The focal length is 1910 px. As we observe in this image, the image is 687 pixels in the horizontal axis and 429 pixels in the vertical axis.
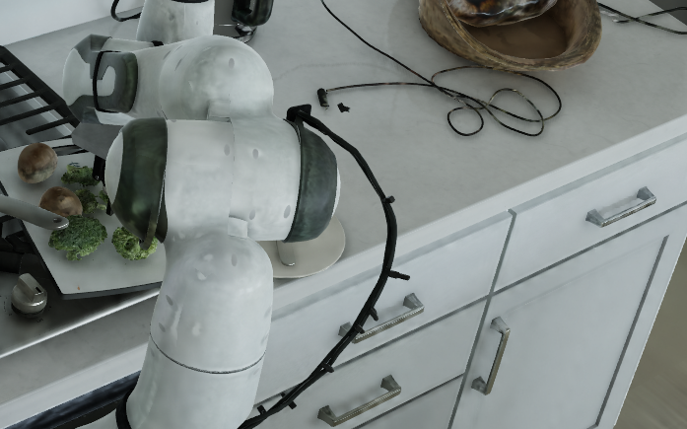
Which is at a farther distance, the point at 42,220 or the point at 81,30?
the point at 81,30

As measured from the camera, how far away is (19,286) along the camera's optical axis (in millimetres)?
2353

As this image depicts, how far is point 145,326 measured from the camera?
2396 millimetres

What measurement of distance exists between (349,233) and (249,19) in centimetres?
43.1

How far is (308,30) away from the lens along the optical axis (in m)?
3.030

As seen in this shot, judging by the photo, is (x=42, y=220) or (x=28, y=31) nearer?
(x=42, y=220)

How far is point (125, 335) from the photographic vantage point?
7.796ft

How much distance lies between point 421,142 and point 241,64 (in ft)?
3.453

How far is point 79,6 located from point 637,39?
0.947 m

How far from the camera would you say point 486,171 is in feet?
9.232

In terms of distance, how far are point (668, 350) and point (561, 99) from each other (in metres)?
1.227

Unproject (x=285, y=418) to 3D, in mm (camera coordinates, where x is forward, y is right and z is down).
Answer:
(2751, -83, 293)

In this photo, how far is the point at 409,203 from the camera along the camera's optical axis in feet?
8.898

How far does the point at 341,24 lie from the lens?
3064mm

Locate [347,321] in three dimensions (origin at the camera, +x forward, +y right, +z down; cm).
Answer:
(271.4, 0.6, 15.2)

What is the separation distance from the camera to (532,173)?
2833 millimetres

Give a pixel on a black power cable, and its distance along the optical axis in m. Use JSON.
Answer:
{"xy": [320, 91], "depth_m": 2.882}

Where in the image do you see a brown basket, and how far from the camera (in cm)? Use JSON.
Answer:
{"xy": [541, 36], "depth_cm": 314.2}
